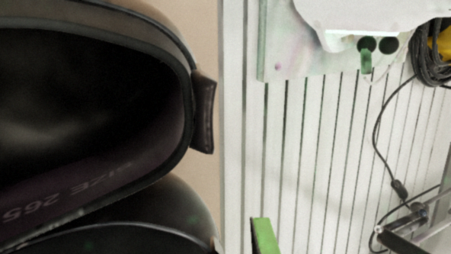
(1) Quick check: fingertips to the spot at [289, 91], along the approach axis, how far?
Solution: 0.284 m
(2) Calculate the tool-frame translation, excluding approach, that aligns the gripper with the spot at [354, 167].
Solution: right by 0.230 m and down by 0.136 m
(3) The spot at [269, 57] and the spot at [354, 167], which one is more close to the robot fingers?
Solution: the spot at [269, 57]
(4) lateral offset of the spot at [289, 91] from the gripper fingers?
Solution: right by 0.107 m
